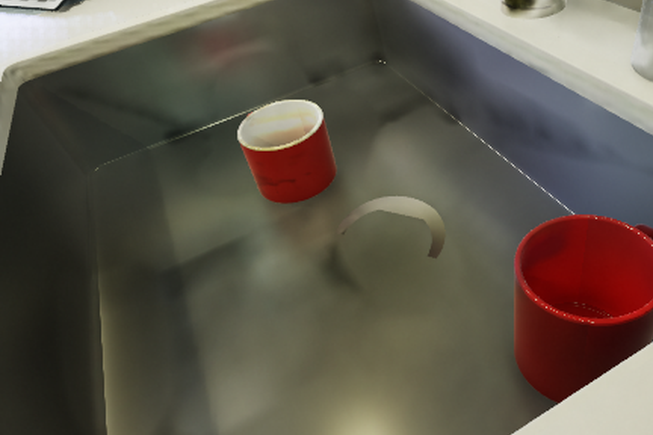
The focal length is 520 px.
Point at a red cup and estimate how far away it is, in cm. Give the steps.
Pixel: (268, 141)
Endpoints: (271, 104), (309, 199)
Apparent span = sqrt((309 - 271)^2 + (199 - 104)^2) = 102 px
True span: about 10.9 cm
Distance = focal length * true span / apparent span = 520 * 10.9 / 102 = 55.6 cm
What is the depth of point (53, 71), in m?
0.563
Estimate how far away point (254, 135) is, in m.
0.542
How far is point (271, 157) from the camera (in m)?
0.489
